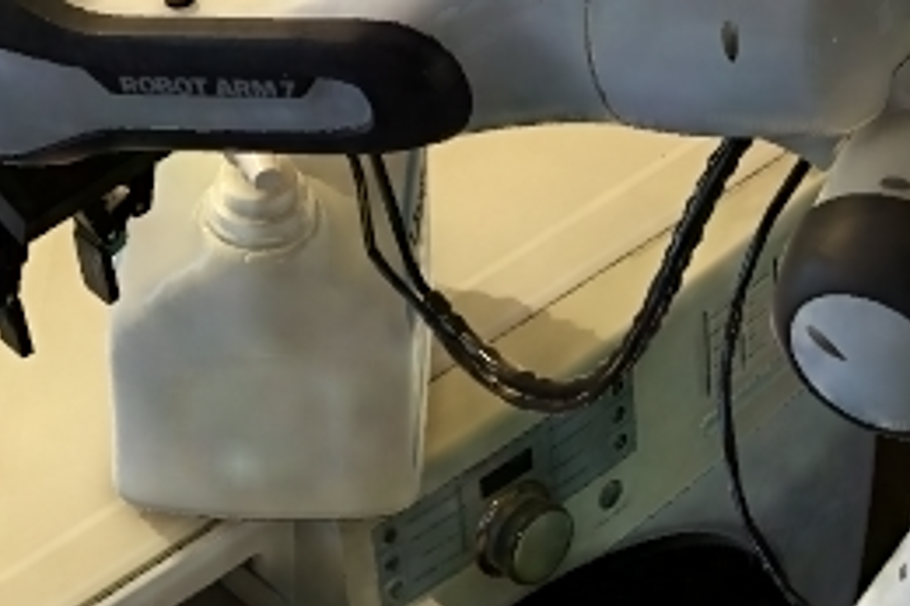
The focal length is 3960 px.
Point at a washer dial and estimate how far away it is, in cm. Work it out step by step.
Pixel: (533, 558)
Endpoints: (500, 568), (563, 506)
Size in the image = √((563 - 500)² + (568 - 506)²) = 88 px
Physical size ≈ 5.0 cm
Distance = focal length × physical size / size in the image = 3960 × 5.0 / 88 = 225.0 cm
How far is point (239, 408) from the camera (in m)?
2.06
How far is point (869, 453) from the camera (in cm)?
254.8
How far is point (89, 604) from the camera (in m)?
2.09
